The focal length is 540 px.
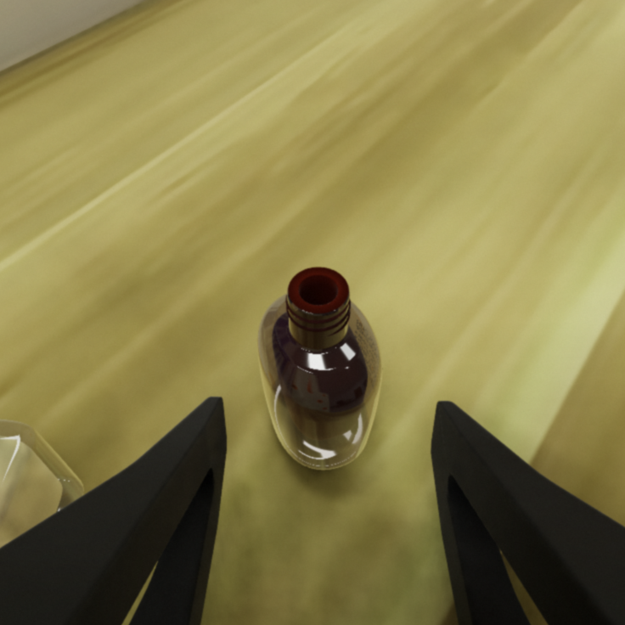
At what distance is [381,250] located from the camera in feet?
0.60

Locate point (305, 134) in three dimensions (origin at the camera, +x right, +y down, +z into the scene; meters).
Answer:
(-0.003, -0.075, 0.226)

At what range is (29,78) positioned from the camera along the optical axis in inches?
10.22

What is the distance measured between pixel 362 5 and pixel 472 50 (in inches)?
2.98

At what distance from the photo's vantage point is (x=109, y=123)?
9.21 inches

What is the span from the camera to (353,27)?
0.935ft

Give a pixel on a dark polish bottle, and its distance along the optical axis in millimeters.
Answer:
(326, 355), 111 millimeters

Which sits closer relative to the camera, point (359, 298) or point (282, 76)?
point (359, 298)

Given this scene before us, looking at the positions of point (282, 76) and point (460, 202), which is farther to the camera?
point (282, 76)

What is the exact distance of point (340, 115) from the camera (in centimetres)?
23.4

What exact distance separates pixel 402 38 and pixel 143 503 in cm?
27.3

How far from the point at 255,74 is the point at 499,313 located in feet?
0.56

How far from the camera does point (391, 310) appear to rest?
16.9 centimetres

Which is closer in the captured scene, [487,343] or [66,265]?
[487,343]

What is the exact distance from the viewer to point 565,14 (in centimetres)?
28.8

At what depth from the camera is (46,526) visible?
6.5 centimetres

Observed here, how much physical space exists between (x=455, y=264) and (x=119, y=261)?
4.46 inches

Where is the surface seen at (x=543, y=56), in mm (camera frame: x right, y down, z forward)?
(111, -123, 262)
